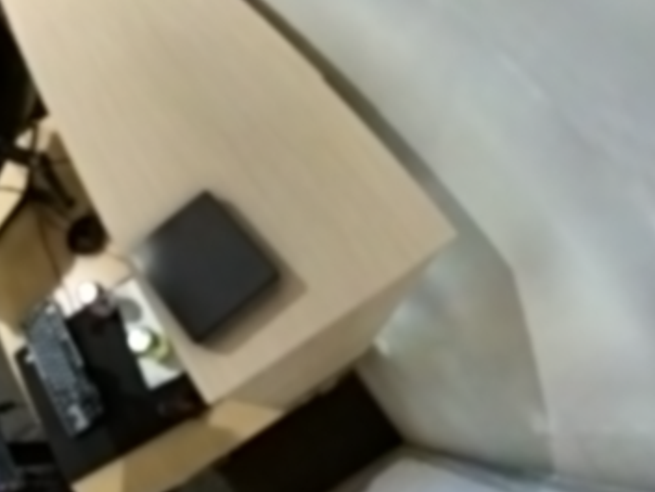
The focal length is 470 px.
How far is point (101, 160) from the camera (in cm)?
42.0
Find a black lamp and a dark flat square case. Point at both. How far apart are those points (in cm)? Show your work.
Black lamp: pixel (97, 231), depth ≈ 121.5 cm
Dark flat square case: pixel (206, 249), depth ≈ 37.4 cm
Gap across the image ≈ 48.7 cm
Depth gap = 121.5 − 37.4 = 84.1 cm
Distance = √(gap across the image² + depth gap²) = √(48.7² + 84.1²) = 97.2 cm
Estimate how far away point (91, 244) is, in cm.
120.6
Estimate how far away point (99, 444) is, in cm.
109.2
